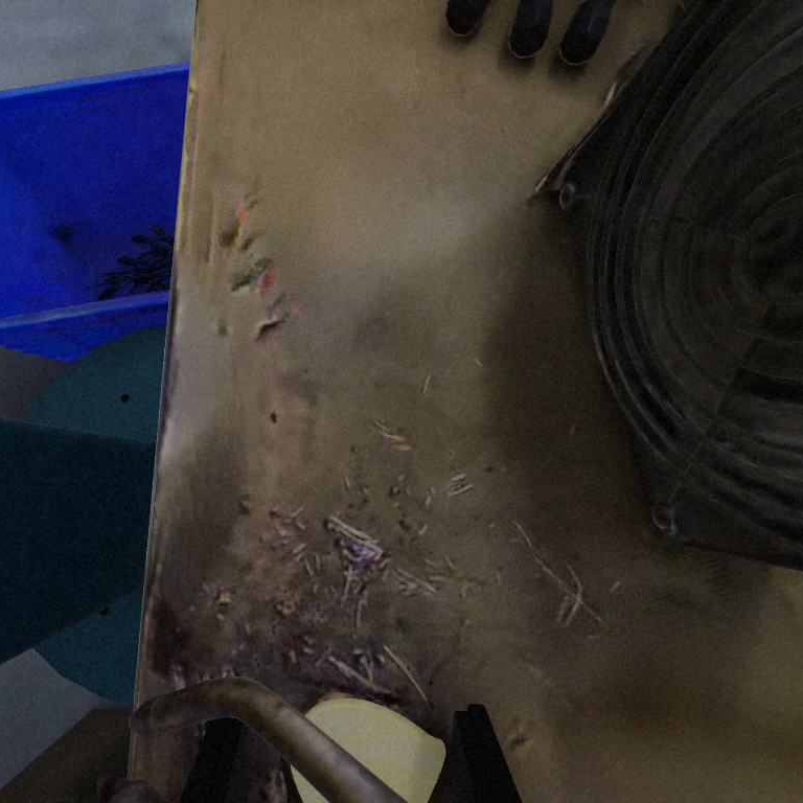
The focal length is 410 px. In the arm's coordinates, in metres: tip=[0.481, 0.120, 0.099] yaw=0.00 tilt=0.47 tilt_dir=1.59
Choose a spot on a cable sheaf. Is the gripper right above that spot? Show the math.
Cable sheaf: at (583, 31)
Going straight down, the gripper lands at: (350, 719)
Offset right in the image ≈ 0.077 m
Offset up in the image ≈ 0.207 m
Image right, in the arm's axes = (cos(yaw), sin(yaw)) = (cos(0.00), sin(0.00)) = (1.000, 0.000)
Image up, in the arm's axes = (-sin(yaw), cos(yaw)) = (0.000, 1.000)
Move = offset right · image right + offset up · image up = 0.077 · (1.000, 0.000) + 0.207 · (0.000, 1.000) = (0.077, 0.207) m
New position = tip + move = (0.481, 0.120) + (0.077, 0.207) = (0.558, 0.327) m
Length of the move = √(0.077² + 0.207²) = 0.221 m
Lined up (within 0.02 m)? 0.221 ≥ 0.02, so no
